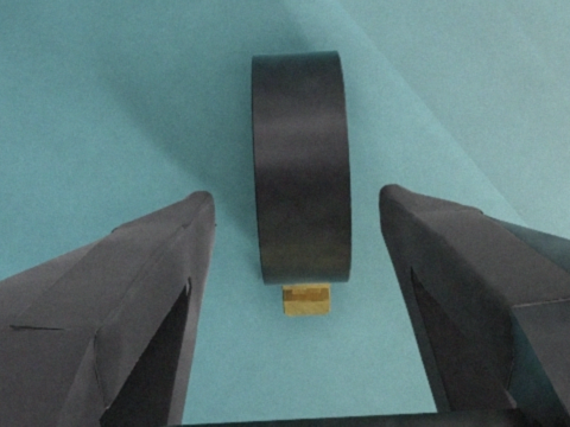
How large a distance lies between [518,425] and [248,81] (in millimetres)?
127

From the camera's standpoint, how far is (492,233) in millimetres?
118

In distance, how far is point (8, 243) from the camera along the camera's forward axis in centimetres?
21.8

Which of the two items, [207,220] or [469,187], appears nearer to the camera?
[207,220]

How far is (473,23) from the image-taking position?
0.634 feet

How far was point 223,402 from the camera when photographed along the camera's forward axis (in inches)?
9.50

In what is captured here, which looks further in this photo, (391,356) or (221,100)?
(391,356)

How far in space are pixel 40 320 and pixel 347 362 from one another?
0.152 m

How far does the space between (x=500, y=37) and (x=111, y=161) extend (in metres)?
0.099

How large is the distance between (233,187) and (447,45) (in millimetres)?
63

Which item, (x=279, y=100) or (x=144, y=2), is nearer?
(x=279, y=100)

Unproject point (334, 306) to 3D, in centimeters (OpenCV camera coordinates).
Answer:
(1.3, 2.5, 22.7)

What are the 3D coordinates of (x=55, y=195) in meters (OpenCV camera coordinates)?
(-0.058, -0.005, 0.212)

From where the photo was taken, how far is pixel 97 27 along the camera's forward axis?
19.3cm

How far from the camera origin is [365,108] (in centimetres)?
20.2

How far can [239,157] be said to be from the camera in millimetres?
207

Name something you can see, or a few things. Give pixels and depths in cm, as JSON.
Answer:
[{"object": "gauge", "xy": [285, 187], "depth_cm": 15.7}]

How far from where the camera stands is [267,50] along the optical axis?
196mm
